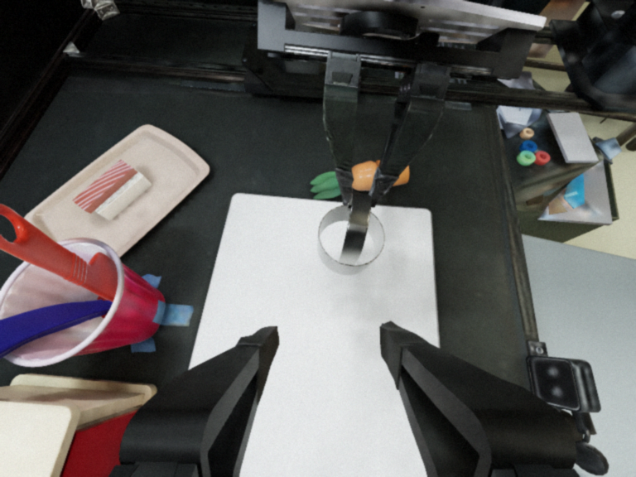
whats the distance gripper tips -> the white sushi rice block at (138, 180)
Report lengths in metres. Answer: Roughly 0.351 meters.
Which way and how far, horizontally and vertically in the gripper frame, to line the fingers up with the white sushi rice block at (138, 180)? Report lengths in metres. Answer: 0.247 meters left and 0.039 meters up.
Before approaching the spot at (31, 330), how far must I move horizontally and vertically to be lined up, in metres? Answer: 0.233 meters left and 0.048 meters down.
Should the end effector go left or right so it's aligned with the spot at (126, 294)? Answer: Left.
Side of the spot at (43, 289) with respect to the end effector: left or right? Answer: Left.
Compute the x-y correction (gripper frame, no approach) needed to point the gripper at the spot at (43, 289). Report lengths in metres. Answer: 0.255 meters left and 0.034 meters down.
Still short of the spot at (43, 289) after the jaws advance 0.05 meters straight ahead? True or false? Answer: True.
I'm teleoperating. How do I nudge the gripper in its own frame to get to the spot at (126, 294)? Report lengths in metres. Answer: 0.168 meters left, 0.029 meters down and 0.077 meters forward.
